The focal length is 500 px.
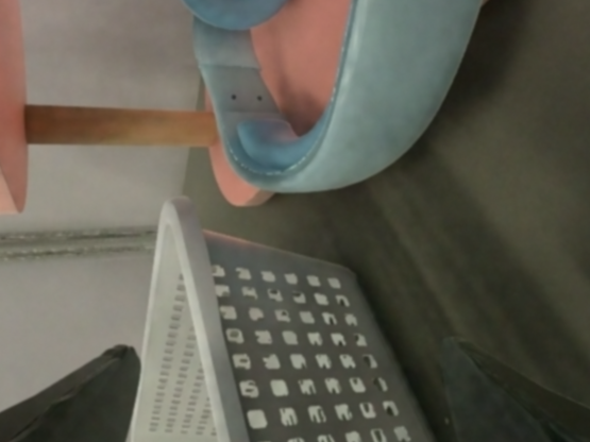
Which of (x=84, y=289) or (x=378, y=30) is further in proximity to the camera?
(x=84, y=289)

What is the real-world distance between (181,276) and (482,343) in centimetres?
57.6

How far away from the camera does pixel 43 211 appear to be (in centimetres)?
65.2

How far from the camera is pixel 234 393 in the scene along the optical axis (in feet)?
0.534

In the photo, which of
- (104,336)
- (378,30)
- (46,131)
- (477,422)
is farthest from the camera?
(104,336)

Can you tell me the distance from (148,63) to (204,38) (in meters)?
0.302

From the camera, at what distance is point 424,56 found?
0.492 feet

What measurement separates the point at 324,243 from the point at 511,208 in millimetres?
146

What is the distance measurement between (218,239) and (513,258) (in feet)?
0.418

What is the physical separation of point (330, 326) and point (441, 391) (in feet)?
0.180

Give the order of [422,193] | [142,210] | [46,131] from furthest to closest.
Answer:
[142,210], [46,131], [422,193]

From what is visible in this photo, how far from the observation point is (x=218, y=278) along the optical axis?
21.5 cm

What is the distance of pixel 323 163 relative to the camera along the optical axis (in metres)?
0.183

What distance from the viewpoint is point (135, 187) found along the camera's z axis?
67.5cm

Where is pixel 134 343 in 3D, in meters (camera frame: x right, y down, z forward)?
(-0.205, 0.156, 0.627)

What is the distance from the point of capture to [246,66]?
29.5cm

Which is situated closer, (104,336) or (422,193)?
(422,193)

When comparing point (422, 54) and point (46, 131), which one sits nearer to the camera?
point (422, 54)

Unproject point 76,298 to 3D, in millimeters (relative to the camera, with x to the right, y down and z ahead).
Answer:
(-290, 102, 648)

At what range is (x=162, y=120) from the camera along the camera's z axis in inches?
16.33

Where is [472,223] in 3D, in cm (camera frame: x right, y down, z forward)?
(7.0, 0.1, 19.8)

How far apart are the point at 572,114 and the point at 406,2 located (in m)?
0.064

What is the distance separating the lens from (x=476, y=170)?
19.5 cm
